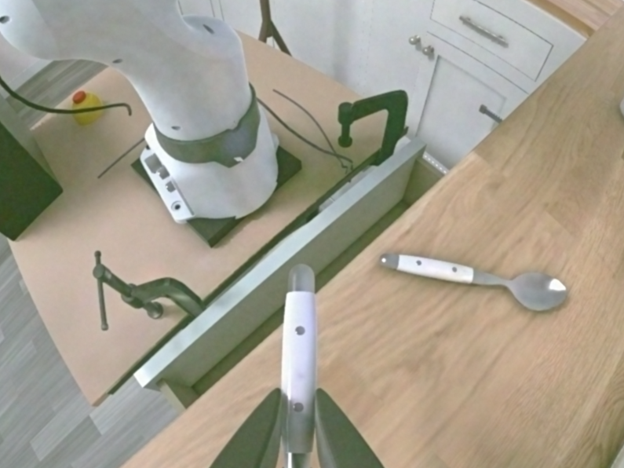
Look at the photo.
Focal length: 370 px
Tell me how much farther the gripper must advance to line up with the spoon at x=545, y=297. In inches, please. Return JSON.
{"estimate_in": 4.8}
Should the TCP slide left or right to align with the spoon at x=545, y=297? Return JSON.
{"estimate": "right"}
